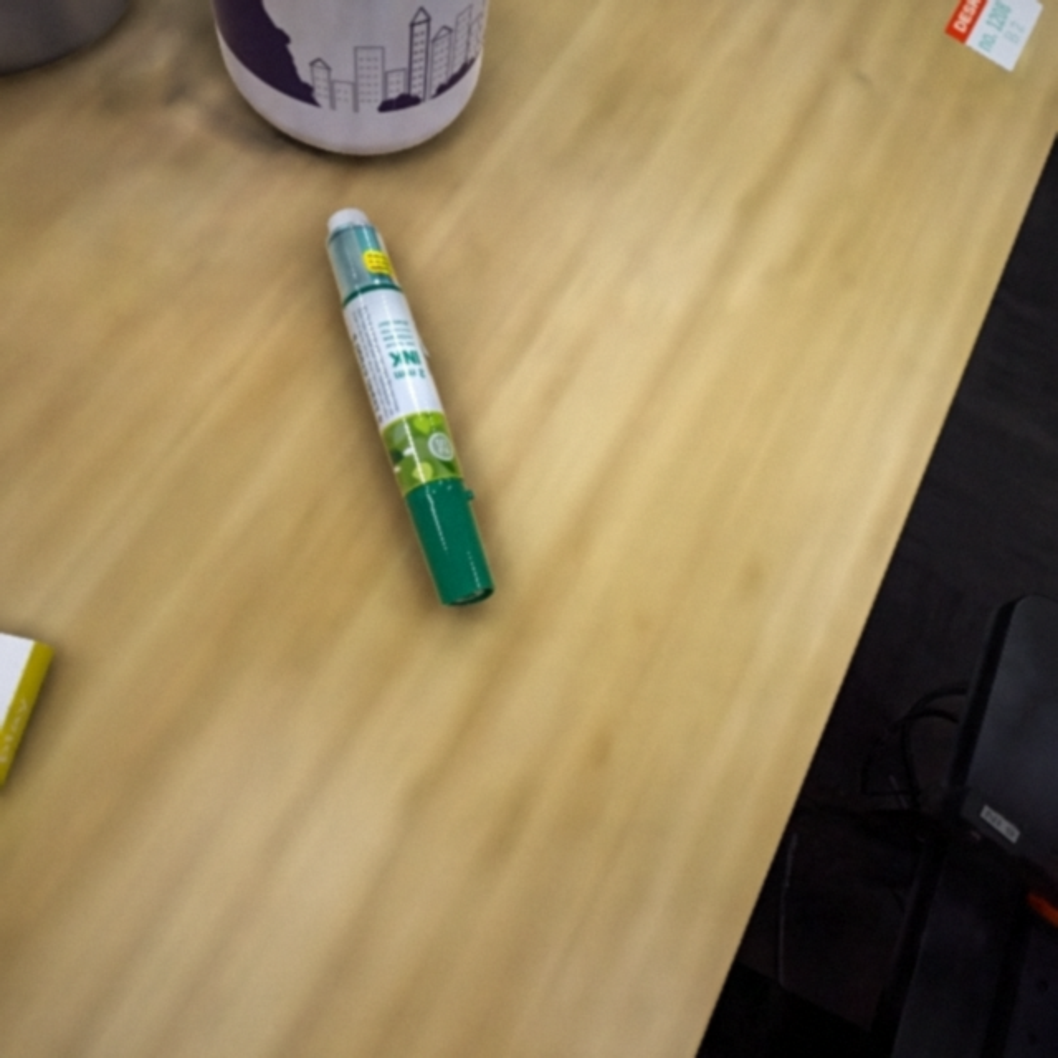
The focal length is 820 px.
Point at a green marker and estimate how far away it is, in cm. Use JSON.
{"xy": [381, 343], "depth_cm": 25.0}
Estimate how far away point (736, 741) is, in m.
0.253
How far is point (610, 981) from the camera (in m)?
0.227
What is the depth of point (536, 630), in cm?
25.3
